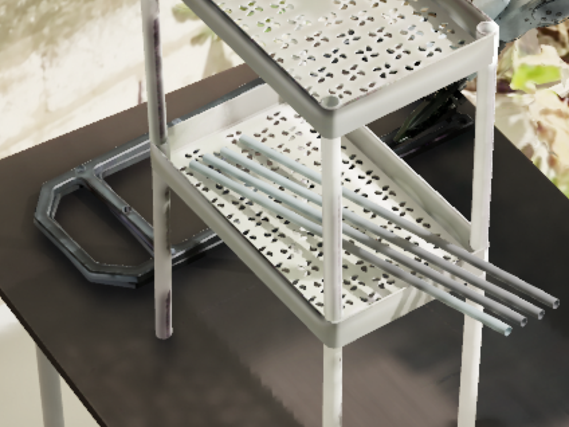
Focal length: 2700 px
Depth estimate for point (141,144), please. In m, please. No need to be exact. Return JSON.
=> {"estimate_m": 2.9}
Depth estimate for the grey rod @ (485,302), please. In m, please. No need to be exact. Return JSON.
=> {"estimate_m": 2.4}
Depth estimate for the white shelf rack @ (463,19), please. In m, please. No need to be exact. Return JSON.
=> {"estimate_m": 2.3}
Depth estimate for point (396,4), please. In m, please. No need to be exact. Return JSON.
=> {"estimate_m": 2.3}
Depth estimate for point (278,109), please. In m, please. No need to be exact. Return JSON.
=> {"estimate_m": 2.6}
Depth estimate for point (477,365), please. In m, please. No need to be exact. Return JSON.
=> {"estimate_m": 2.5}
